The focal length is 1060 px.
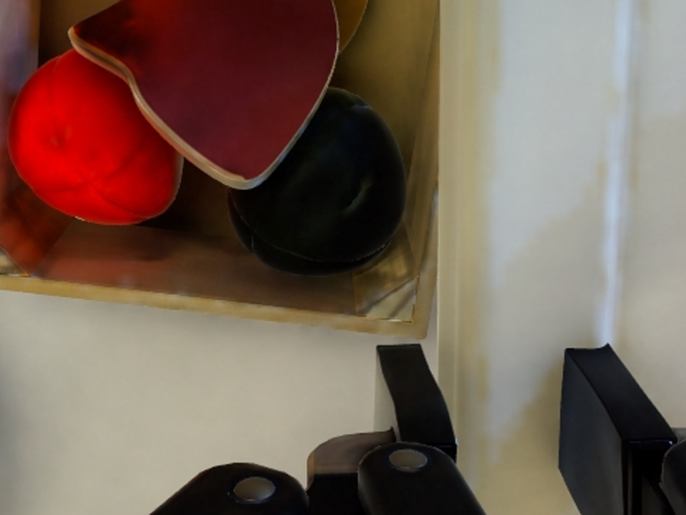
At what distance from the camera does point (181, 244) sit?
33.5 cm

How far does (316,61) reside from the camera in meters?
0.283

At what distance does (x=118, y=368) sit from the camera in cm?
36.6

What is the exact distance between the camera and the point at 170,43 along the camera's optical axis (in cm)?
27.9

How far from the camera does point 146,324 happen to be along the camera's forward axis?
0.361m

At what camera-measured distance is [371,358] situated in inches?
14.47

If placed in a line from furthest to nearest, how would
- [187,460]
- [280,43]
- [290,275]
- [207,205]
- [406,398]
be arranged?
[187,460] > [207,205] > [290,275] > [280,43] > [406,398]

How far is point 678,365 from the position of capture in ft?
0.572

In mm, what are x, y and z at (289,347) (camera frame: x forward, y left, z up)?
(365, 19, -31)

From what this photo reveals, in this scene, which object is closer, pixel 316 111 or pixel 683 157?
pixel 683 157

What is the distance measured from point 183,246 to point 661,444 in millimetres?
217

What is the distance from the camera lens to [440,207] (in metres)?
0.171

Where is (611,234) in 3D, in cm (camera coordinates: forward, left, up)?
(16.3, -4.0, 0.4)

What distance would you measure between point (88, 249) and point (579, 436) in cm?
19.6

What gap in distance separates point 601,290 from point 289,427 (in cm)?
22.5

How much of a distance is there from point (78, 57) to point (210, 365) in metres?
0.124

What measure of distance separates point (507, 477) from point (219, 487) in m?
0.069

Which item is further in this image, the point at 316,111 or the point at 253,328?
the point at 253,328

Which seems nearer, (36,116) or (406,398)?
(406,398)

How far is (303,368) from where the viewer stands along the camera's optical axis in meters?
0.368

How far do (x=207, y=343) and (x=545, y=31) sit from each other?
0.766 ft

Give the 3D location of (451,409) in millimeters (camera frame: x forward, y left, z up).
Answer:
(177, -18, -25)

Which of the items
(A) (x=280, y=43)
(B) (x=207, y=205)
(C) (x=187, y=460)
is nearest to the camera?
(A) (x=280, y=43)
